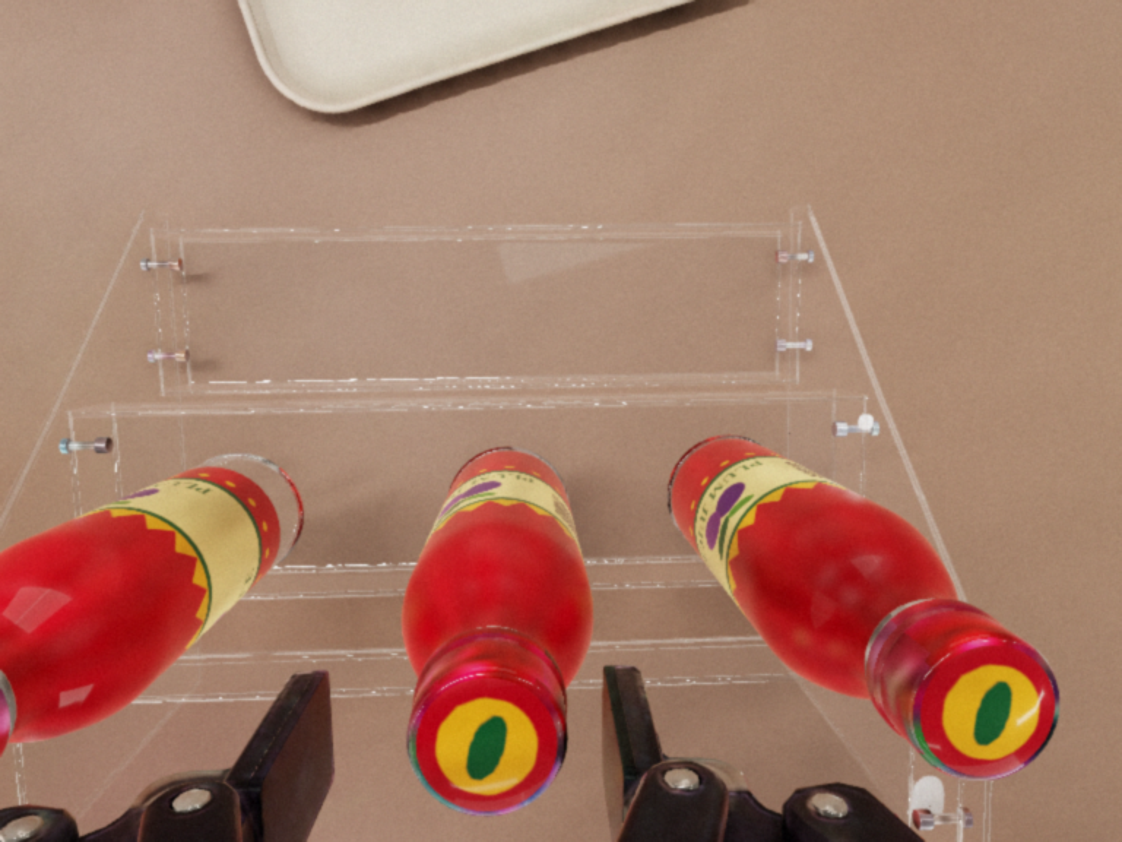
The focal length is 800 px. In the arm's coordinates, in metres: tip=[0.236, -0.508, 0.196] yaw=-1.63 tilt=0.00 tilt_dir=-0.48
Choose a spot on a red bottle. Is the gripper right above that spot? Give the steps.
Red bottle: at (139, 588)
Spot straight below the gripper: (492, 537)
Gap right in the image ≈ -0.080 m
Gap up in the image ≈ 0.012 m (measured in the arm's xy plane; from this camera angle, the point appears below the landing spot)
Image right, in the arm's axes = (cos(yaw), sin(yaw)) = (cos(-1.63), sin(-1.63)) = (-0.059, -0.998)
Image up, in the arm's axes = (-sin(yaw), cos(yaw)) = (0.998, -0.059)
Move = gap right × image right + gap up × image up = -0.080 × (-0.059, -0.998) + 0.012 × (0.998, -0.059) = (0.017, 0.079) m
Goal = tip + move = (0.236, -0.508) + (0.017, 0.079) = (0.253, -0.429) m
Distance to move = √(0.017² + 0.079²) = 0.081 m
Lined up (within 0.02 m)? 0.081 ≥ 0.02, so no
